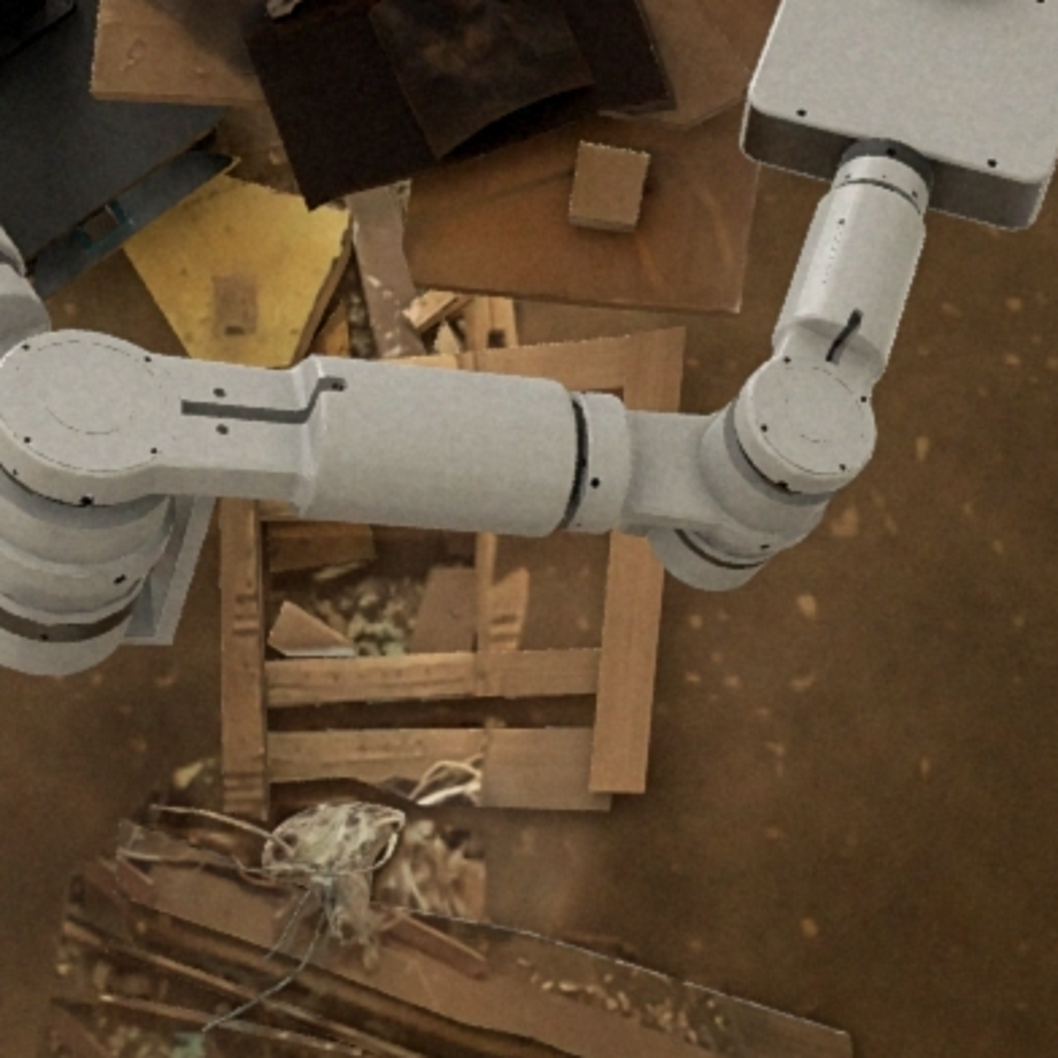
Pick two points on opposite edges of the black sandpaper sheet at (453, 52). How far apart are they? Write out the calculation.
Physical size ≈ 11.0 cm
Edges: (396, 80), (556, 2)
Size in the image = √((556 - 396)² + (80 - 2)²) = 178 px
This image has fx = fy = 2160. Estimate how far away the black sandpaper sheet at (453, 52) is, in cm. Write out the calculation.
Depth = focal length × physical size / size in the image = 2160 × 11.0 / 178 = 133.5 cm
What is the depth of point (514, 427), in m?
0.961
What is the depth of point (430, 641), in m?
2.276
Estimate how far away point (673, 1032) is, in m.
2.192
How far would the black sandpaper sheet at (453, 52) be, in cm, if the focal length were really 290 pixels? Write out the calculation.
Depth = focal length × physical size / size in the image = 290 × 11.0 / 178 = 17.9 cm
